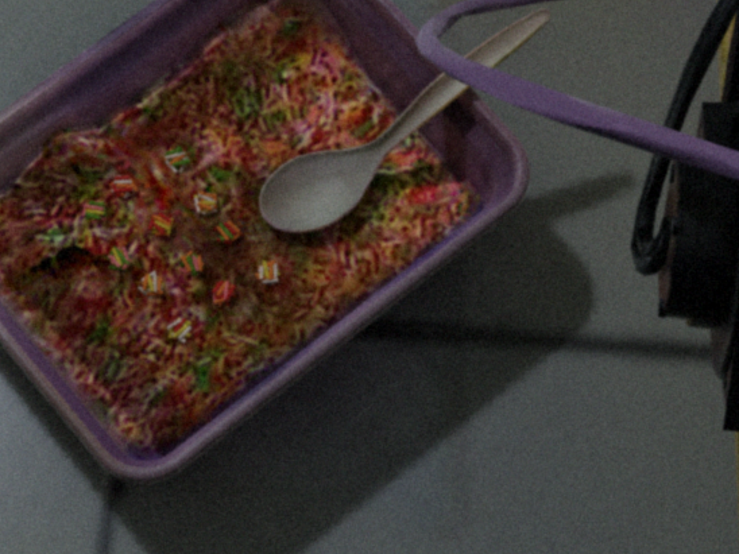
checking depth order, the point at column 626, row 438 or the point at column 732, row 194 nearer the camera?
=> The point at column 732, row 194, by the look of it.
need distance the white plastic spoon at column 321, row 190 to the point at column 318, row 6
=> Best guess: 0.080 metres.
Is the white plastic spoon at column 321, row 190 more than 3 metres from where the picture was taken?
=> No.
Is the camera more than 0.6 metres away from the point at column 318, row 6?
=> Yes.
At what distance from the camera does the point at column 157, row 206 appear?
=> The camera is 1.017 metres from the point at column 157, row 206.
